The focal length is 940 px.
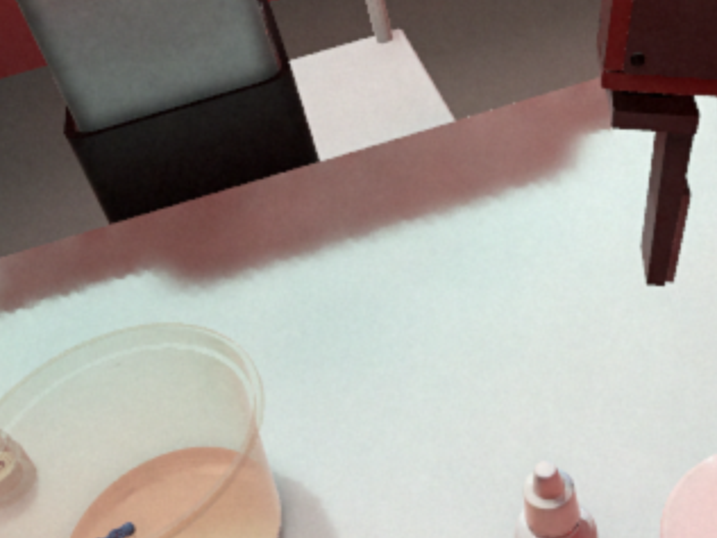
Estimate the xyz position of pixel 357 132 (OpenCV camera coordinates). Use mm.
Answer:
(0, -177, 1224)

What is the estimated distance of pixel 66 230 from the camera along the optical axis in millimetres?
2068

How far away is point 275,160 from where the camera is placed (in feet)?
2.293

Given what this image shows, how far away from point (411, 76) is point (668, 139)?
3.381 feet

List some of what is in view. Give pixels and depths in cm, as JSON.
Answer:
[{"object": "large clear plastic bowl", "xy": [32, 480], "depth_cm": 41.1}]

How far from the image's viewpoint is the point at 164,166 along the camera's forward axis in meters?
0.685

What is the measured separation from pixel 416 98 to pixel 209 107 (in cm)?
63.1

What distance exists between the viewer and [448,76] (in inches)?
87.35

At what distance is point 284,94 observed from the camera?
26.44 inches

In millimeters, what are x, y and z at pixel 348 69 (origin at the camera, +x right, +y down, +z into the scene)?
(-13, -290, 1367)

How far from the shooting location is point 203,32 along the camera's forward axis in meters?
0.641

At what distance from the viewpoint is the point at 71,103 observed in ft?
2.158

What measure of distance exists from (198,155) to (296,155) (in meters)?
0.071

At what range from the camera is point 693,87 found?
0.937 ft

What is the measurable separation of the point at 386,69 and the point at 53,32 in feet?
2.520
